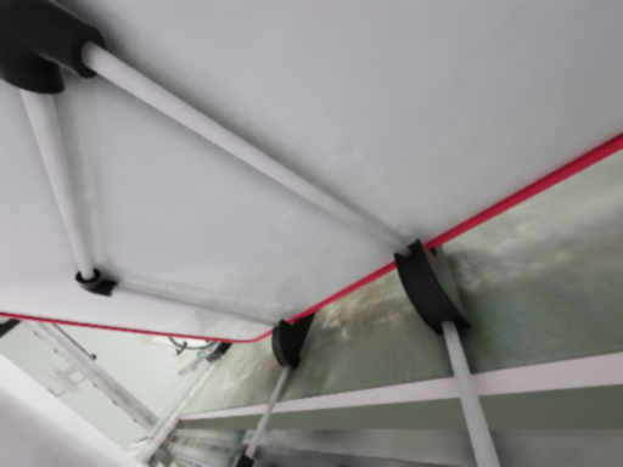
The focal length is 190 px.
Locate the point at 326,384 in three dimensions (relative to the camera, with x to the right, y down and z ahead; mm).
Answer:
(10, 101, 129)

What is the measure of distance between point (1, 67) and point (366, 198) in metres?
0.11

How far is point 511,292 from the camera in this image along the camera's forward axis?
0.08m

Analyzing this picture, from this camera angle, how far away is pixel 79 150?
0.234ft

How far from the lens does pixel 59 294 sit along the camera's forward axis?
0.15 m

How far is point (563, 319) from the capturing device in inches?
2.57

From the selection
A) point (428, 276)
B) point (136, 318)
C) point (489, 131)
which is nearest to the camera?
point (489, 131)

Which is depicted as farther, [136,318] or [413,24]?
[136,318]

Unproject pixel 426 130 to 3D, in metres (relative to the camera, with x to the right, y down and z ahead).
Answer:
(0.041, -0.037, 0.069)

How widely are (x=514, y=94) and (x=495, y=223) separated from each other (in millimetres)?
89

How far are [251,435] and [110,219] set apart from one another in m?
0.21

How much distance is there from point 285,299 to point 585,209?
184 mm

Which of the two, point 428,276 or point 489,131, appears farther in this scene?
point 428,276

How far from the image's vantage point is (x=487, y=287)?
0.10 meters

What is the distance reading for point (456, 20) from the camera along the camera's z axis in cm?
4.9

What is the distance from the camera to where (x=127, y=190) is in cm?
8.4

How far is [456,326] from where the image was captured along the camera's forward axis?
0.09 meters
